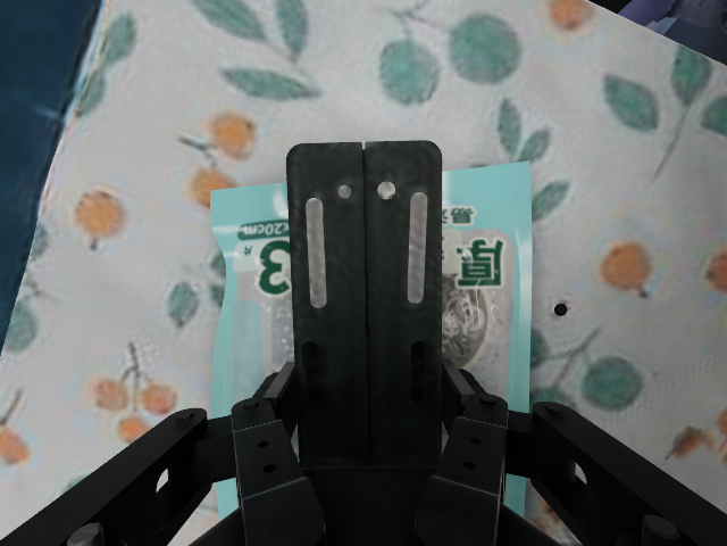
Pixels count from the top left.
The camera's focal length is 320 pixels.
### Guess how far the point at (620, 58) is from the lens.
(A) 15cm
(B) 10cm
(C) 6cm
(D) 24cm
(A) 15cm

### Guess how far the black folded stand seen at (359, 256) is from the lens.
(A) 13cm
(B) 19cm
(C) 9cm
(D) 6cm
(A) 13cm

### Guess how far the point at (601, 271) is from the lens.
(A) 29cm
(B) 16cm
(B) 16cm

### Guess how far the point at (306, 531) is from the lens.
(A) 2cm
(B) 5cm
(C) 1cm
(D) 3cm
(B) 5cm

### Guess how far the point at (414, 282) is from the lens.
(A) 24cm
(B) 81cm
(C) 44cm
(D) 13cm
(D) 13cm

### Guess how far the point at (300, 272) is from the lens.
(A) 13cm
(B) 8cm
(A) 13cm

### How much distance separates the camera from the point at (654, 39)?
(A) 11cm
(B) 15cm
(B) 15cm

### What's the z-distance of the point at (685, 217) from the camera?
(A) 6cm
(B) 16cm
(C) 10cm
(B) 16cm

